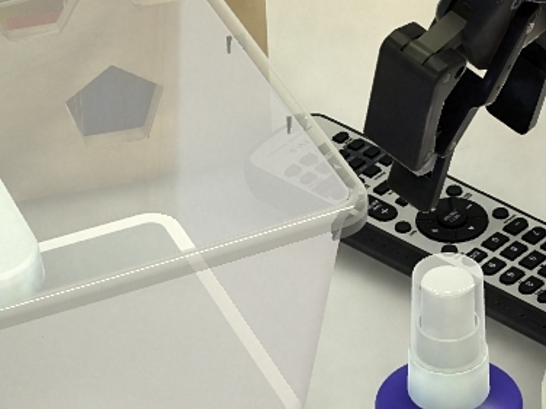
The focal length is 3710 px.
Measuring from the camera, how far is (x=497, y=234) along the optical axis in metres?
1.528

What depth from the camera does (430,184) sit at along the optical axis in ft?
4.800

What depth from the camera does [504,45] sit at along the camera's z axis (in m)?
1.419

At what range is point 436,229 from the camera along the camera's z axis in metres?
1.532

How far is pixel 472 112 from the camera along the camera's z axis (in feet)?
4.713

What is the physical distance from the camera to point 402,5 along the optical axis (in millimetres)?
1709

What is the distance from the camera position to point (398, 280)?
5.063 ft

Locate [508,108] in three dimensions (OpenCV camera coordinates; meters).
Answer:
(0.096, -0.039, 1.515)

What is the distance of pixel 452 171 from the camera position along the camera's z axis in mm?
1603
